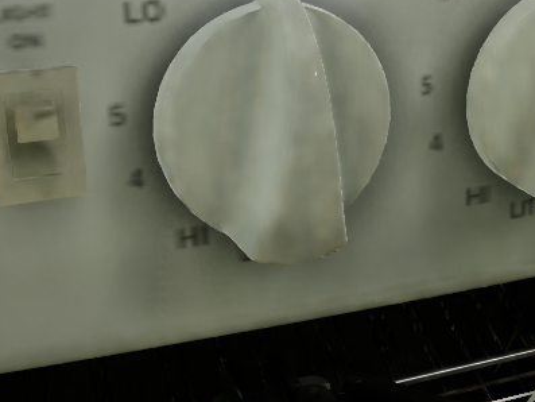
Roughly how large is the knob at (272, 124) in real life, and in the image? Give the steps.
Physical size ≈ 5.0 cm
Edges: (217, 230), (331, 13)
Size in pixels = sqrt((331 - 217)^2 + (230 - 13)^2) = 245 px
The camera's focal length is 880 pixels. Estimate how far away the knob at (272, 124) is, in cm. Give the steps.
Depth = focal length * physical size / size in pixels = 880 * 5.0 / 245 = 18.0 cm
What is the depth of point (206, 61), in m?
0.170
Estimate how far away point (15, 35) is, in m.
0.170
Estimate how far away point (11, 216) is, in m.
0.181
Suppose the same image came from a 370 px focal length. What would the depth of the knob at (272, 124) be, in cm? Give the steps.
Depth = focal length * physical size / size in pixels = 370 * 5.0 / 245 = 7.6 cm
